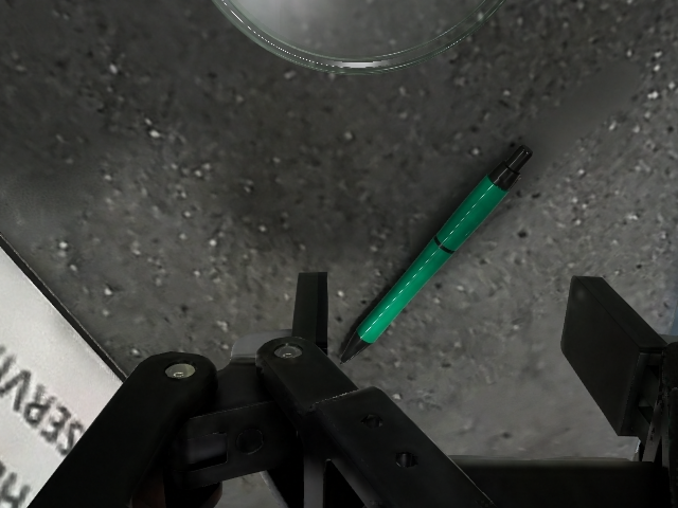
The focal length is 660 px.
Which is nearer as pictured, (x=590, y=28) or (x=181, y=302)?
(x=590, y=28)

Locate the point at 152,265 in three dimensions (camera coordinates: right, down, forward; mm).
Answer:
(-84, 5, 295)

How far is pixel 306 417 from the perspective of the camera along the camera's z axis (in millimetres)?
99

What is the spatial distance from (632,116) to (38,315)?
265 millimetres

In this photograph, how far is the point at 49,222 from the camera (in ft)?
0.909

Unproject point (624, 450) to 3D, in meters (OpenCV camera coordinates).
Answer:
(0.178, 0.123, 0.413)

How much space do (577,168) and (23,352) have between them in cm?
24.8

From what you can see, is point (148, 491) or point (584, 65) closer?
point (148, 491)

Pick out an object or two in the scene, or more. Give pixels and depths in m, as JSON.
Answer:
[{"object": "green pen", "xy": [447, 248], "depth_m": 0.284}]

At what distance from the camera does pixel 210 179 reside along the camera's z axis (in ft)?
0.881

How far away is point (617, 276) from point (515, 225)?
0.211 feet

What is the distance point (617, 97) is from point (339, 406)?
210mm

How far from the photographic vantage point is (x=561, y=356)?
352 millimetres

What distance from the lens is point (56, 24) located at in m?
0.226

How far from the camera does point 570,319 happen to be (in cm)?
16.4

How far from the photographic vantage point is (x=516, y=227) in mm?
294

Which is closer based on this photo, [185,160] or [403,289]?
[185,160]

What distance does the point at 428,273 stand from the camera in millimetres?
293
